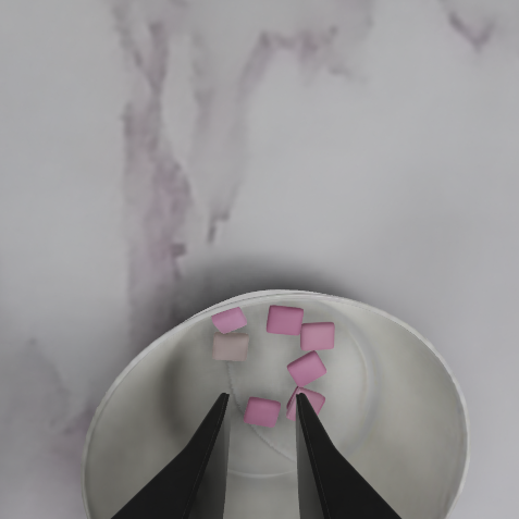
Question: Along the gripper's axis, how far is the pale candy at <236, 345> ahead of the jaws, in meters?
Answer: 0.033 m.

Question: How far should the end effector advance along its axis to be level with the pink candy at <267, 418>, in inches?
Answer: 1.5 in.

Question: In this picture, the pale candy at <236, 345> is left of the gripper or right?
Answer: Left.

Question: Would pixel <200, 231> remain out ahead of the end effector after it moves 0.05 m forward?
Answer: No.

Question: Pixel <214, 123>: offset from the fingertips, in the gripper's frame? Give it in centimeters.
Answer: Left: 1.9 cm, up: 9.6 cm, forward: 3.3 cm.

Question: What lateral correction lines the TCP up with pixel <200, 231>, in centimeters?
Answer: Left: 2.6 cm.

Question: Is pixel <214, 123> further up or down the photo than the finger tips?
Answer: Up.

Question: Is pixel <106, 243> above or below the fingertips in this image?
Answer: Above.

